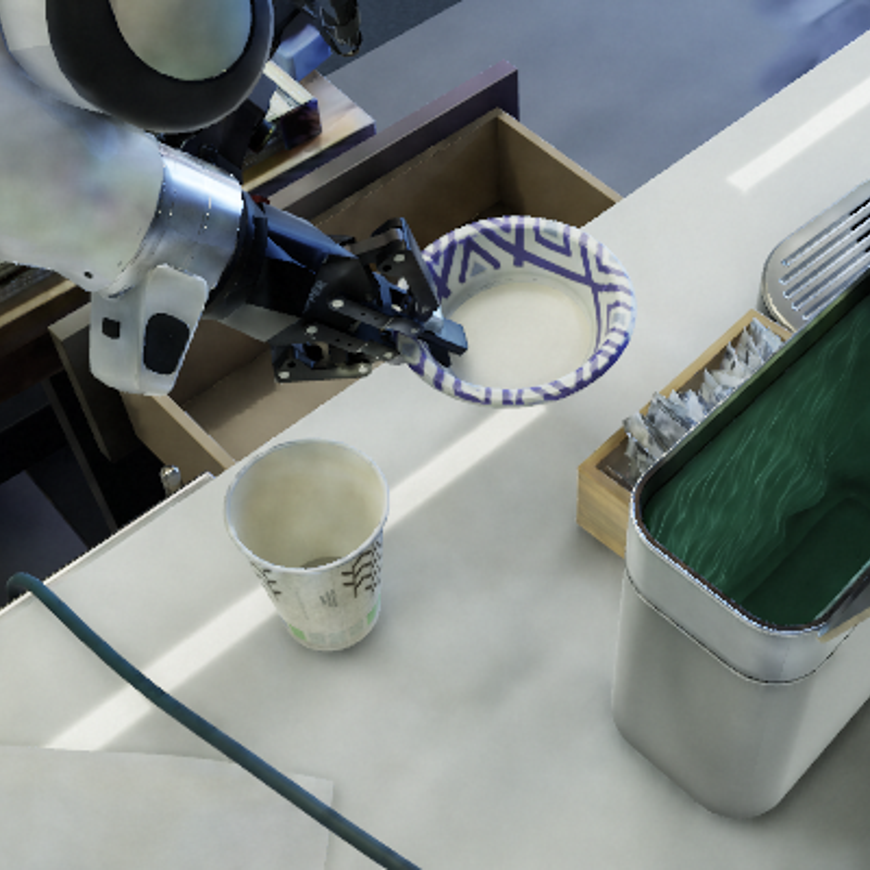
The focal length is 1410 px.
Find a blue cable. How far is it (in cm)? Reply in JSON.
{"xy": [120, 666], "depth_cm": 77.3}
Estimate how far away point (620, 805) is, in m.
0.795
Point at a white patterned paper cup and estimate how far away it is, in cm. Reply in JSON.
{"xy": [279, 523], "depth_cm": 83.1}
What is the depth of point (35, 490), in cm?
193.5
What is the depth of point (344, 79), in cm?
247.0
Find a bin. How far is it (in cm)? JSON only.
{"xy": [694, 601], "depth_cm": 64.9}
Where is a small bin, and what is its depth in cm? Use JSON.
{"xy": [684, 714], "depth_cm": 73.5}
